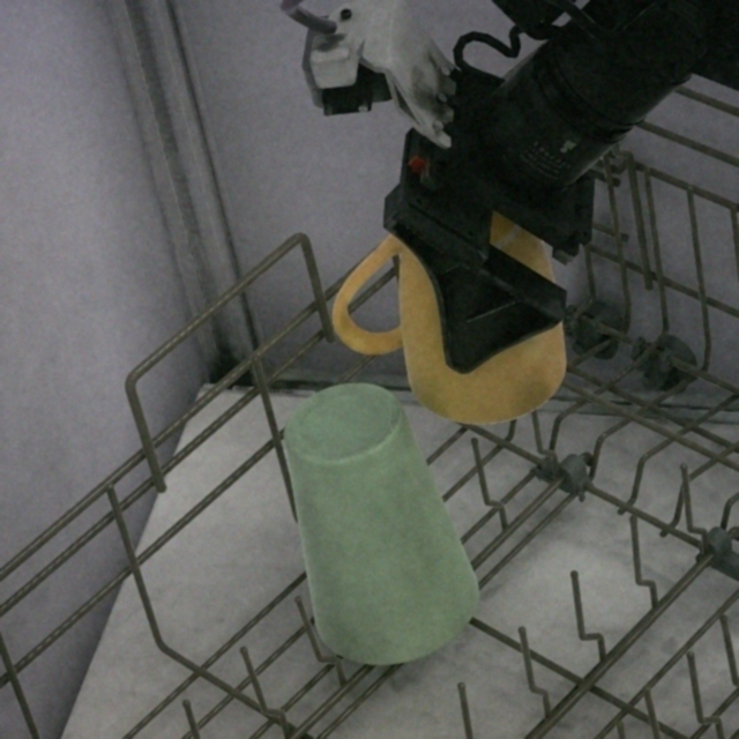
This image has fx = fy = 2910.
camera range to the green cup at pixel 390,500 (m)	1.4
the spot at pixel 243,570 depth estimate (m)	1.6
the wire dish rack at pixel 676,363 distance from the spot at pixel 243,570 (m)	0.3
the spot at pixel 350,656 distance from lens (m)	1.5
